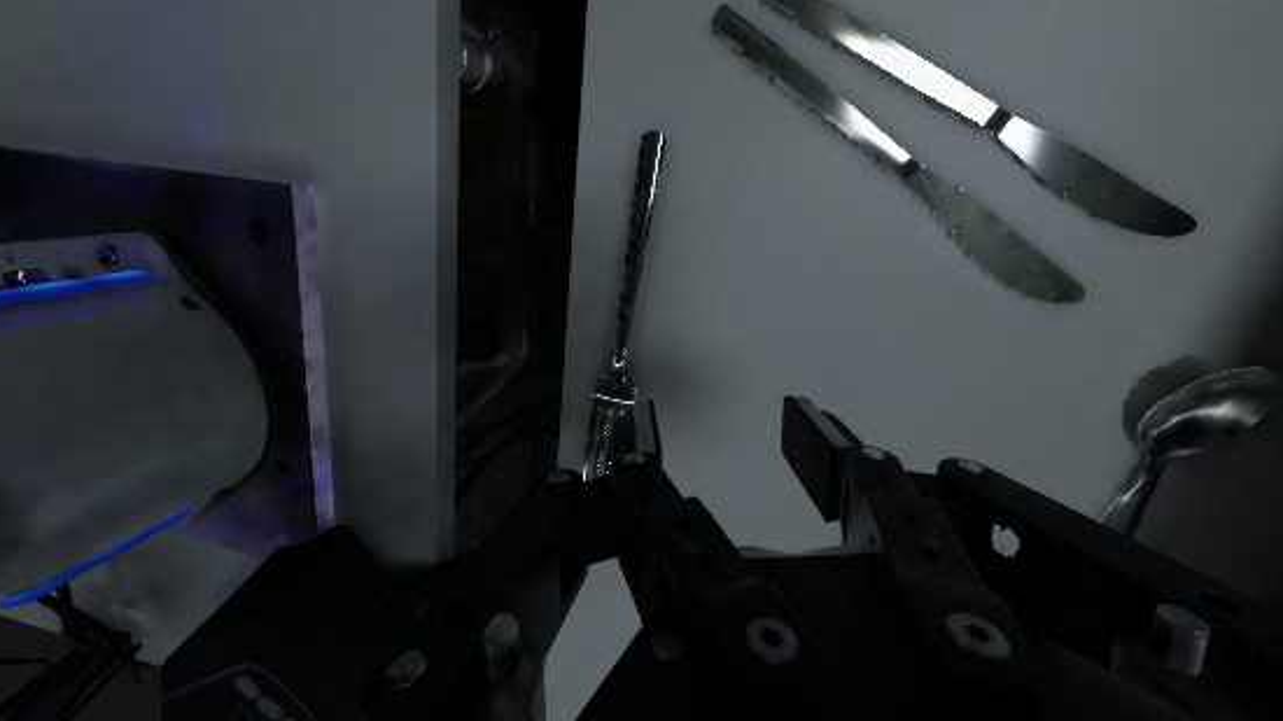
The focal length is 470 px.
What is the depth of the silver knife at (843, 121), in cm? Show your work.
Physical span: about 21.3 cm
Edges: (713, 14), (1066, 303)
Apparent span = sqrt((1066 - 713)^2 + (303 - 14)^2) = 456 px
Distance from the camera = focal length * physical span / apparent span = 470 * 21.3 / 456 = 22.0 cm
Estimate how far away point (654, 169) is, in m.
0.236
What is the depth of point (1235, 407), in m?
0.211
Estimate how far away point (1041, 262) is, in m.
0.216
